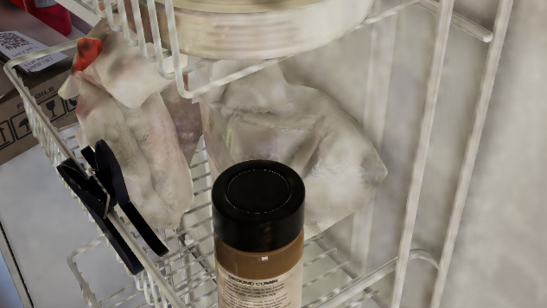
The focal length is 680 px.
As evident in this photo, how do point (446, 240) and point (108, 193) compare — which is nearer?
point (446, 240)

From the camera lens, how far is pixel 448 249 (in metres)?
0.32

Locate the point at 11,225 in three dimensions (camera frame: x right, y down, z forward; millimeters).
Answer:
(-511, 139, 1336)

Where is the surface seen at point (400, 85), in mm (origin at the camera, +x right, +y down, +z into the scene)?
(61, -33, 327)

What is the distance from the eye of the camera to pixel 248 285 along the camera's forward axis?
1.069ft

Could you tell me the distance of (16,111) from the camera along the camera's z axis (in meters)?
1.19

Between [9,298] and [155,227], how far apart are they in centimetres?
125.7

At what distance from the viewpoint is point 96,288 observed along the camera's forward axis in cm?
160.9

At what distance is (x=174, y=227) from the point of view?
43.6cm

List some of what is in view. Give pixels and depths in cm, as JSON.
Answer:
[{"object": "black clip", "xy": [98, 187], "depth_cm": 36.2}]

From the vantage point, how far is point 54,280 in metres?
1.50

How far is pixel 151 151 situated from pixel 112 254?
122.6 cm

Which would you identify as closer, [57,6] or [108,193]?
[108,193]

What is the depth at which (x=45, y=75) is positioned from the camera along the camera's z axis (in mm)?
1216

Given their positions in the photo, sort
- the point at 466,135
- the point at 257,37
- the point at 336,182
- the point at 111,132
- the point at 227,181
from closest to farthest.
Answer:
the point at 257,37 < the point at 466,135 < the point at 227,181 < the point at 336,182 < the point at 111,132

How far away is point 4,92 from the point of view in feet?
3.79

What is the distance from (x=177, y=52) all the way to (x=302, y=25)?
0.05 meters

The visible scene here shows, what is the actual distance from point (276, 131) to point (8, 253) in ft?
3.80
